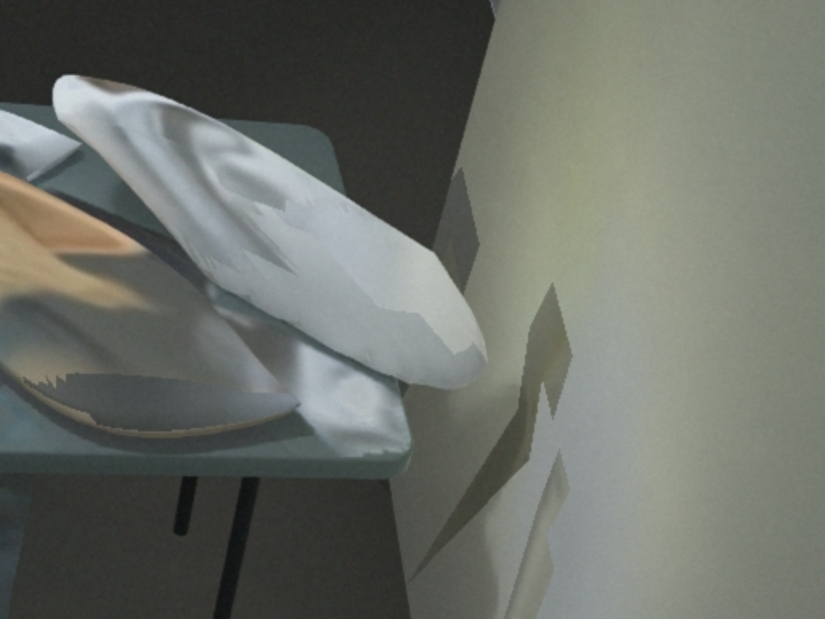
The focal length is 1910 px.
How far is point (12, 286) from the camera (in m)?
2.377
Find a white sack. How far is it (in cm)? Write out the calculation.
Pixel: (336, 242)
Endpoints: (53, 98), (484, 367)
Apparent size = √((484 − 53)² + (367 − 98)²) = 508 px
True size ≈ 65.4 cm
Distance from the camera = focal length × true size / apparent size = 1910 × 65.4 / 508 = 245.9 cm
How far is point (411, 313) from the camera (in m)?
2.446
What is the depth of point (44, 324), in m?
2.345
